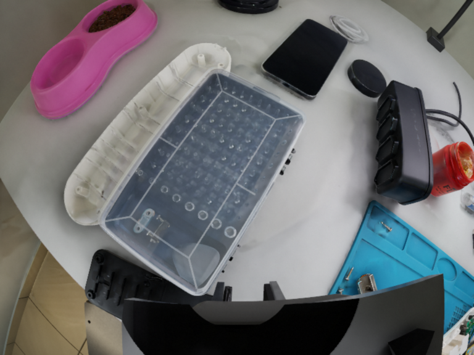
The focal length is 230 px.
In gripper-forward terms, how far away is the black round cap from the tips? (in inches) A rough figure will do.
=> Roughly 5 in
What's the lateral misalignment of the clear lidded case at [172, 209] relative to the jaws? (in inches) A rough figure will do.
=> Left: 2 in
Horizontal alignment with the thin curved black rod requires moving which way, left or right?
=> Right
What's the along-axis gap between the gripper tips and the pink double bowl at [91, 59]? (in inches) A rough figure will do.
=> Roughly 4 in
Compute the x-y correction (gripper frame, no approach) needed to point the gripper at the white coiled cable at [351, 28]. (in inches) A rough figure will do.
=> Right: 7 in; up: 12 in
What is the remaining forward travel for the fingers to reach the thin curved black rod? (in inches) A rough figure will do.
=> Roughly 3 in
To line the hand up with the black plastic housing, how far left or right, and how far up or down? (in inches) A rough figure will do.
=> Right: 6 in; up: 4 in
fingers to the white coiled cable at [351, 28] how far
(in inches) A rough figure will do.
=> Roughly 15 in
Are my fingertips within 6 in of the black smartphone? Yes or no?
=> No
